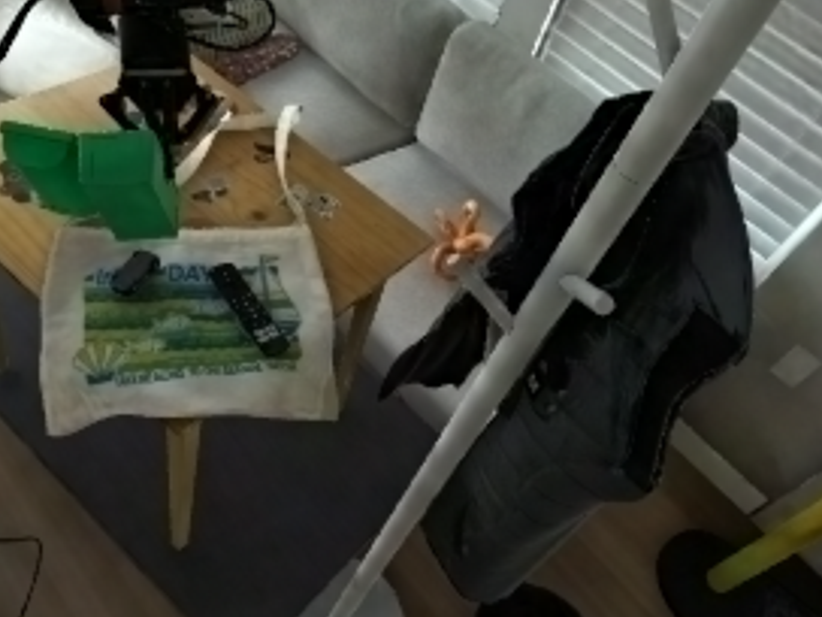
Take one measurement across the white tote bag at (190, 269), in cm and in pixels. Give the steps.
Actual size ~ 34.6 cm
Endpoints: (45, 279), (320, 261)
Size in the image = sqrt((320 - 45)**2 + (279 - 261)**2) = 276 px
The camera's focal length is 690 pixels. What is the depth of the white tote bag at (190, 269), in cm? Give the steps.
Depth = focal length * actual size / size in the image = 690 * 34.6 / 276 = 86.5 cm
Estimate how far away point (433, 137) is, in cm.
201.2
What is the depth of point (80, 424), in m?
0.79
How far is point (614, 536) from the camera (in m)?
1.92
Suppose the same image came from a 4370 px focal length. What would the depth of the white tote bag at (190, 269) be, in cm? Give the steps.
Depth = focal length * actual size / size in the image = 4370 * 34.6 / 276 = 547.8 cm
